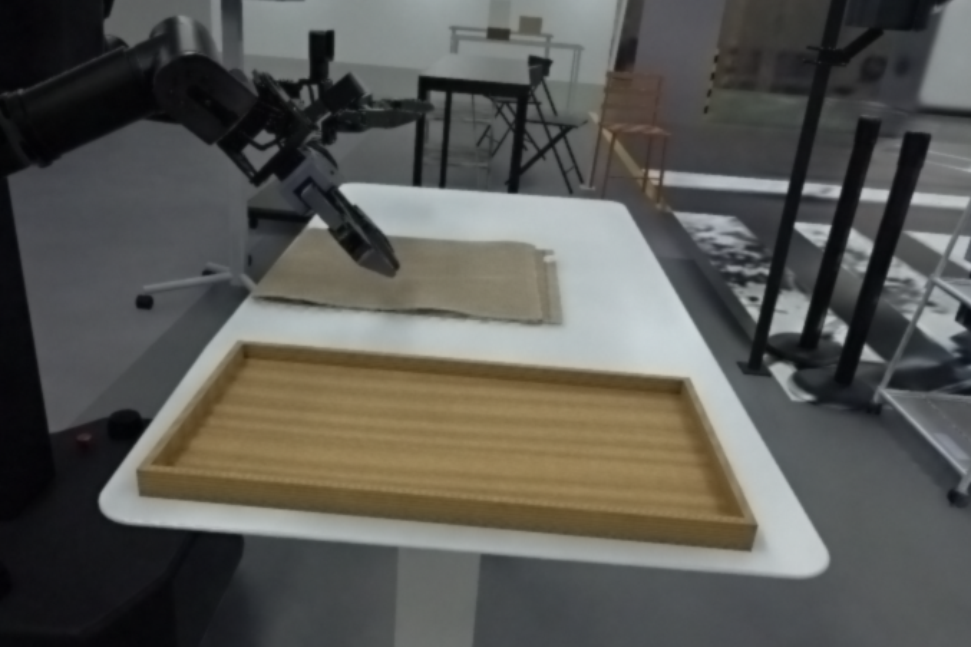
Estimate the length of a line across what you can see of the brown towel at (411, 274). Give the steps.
Actual size ≈ 40.6 cm
Endpoints: (272, 265), (559, 285)
Size in pixels = √((559 − 272)² + (285 − 265)²) = 288 px
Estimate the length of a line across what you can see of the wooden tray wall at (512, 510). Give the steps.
Actual size ≈ 47.2 cm
Endpoints: (136, 477), (745, 531)
Size in pixels = √((745 − 136)² + (531 − 477)²) = 611 px
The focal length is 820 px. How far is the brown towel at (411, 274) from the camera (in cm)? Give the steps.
Depth = focal length × actual size / size in pixels = 820 × 40.6 / 288 = 115.6 cm
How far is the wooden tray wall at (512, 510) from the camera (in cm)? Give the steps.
Depth = focal length × actual size / size in pixels = 820 × 47.2 / 611 = 63.3 cm
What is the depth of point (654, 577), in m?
1.837
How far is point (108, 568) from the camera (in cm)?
125.2
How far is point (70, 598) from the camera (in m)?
1.188
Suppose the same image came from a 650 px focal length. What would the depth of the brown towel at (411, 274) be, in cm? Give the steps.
Depth = focal length × actual size / size in pixels = 650 × 40.6 / 288 = 91.6 cm
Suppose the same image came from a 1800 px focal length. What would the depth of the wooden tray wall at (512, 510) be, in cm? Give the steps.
Depth = focal length × actual size / size in pixels = 1800 × 47.2 / 611 = 139.1 cm
